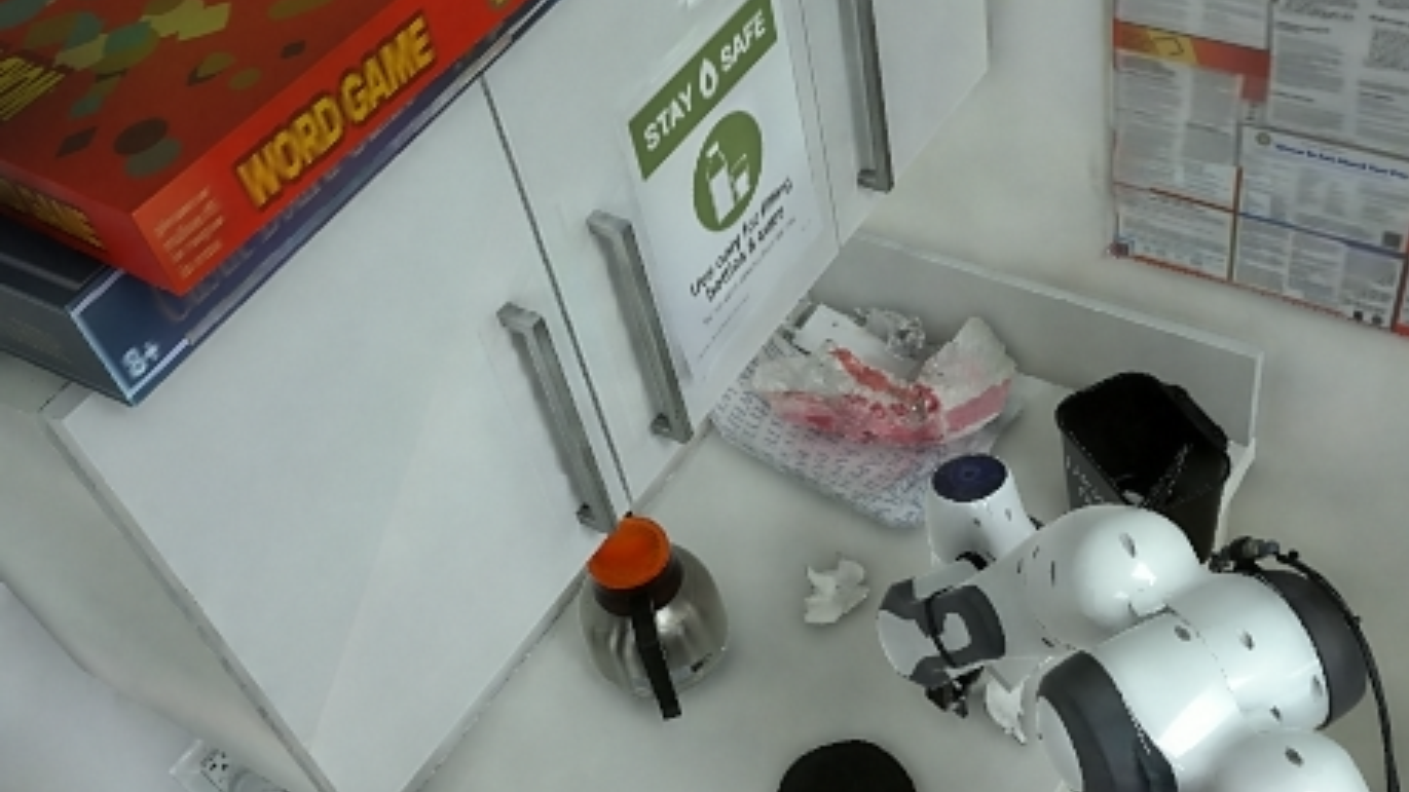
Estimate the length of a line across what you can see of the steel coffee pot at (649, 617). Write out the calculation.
True span ≈ 15.8 cm
Opposite edges: (592, 661), (727, 609)
Span in pixels = √((727 − 592)² + (661 − 609)²) = 145 px
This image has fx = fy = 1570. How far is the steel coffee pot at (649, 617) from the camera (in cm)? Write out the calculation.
Distance from the camera = focal length × true span ÷ span in pixels = 1570 × 15.8 ÷ 145 = 171.1 cm
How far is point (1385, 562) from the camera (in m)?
1.915
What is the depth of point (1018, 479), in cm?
188.9
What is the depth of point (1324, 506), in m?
1.903
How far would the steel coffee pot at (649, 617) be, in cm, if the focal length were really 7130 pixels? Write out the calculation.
Distance from the camera = focal length × true span ÷ span in pixels = 7130 × 15.8 ÷ 145 = 776.9 cm
